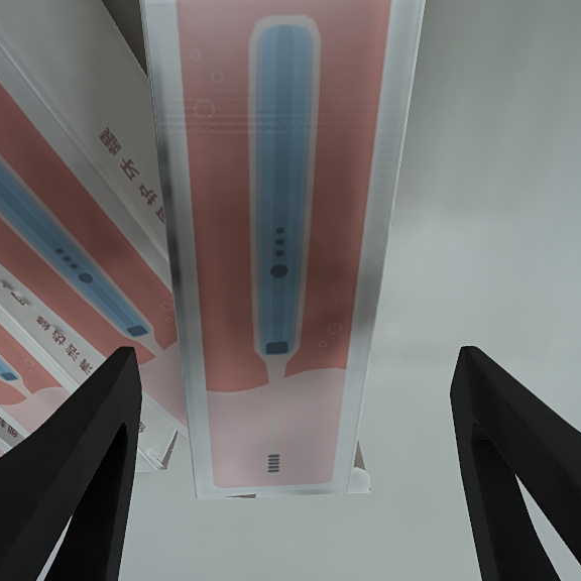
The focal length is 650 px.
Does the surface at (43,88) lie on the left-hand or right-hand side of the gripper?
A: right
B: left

B

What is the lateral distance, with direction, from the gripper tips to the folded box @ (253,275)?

0.009m left

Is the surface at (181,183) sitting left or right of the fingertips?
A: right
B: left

B

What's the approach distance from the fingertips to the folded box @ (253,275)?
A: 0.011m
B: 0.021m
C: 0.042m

B

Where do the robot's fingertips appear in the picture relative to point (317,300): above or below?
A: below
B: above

A

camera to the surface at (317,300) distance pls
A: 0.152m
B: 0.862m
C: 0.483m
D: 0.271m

A

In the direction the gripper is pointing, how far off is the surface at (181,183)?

0.019m

